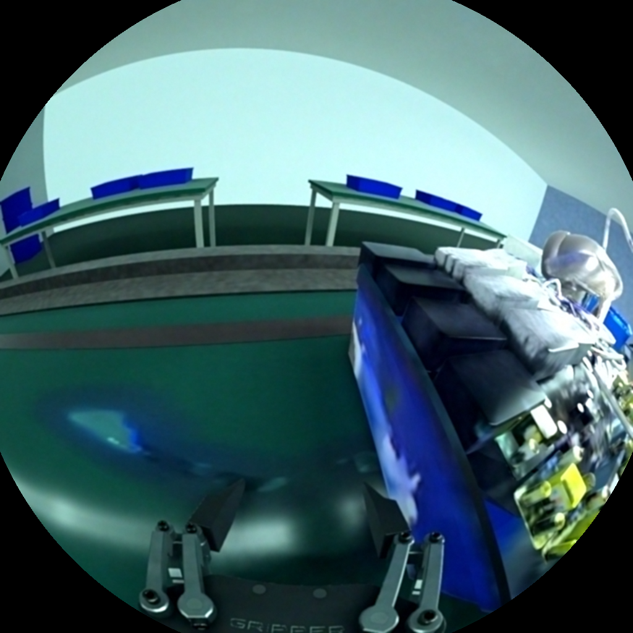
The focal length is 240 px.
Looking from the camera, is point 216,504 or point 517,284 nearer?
point 216,504

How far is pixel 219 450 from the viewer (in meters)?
0.162

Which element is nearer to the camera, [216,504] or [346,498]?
[216,504]

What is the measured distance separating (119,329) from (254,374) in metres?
0.205

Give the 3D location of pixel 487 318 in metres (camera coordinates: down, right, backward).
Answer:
(0.001, 0.127, -0.144)

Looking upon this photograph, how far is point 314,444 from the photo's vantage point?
182mm

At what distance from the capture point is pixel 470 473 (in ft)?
0.232

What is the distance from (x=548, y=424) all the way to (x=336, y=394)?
18.6 centimetres

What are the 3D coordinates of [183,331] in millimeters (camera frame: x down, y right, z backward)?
(19, -164, -261)

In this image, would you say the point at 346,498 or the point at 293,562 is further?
the point at 346,498

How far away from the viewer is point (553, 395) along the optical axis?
10.6 cm

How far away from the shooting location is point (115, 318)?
0.255 metres

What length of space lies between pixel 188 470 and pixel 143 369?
0.412ft

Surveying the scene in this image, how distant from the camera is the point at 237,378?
22.5 centimetres

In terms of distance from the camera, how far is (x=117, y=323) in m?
0.249

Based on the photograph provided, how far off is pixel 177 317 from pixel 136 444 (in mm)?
178

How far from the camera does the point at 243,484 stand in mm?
124
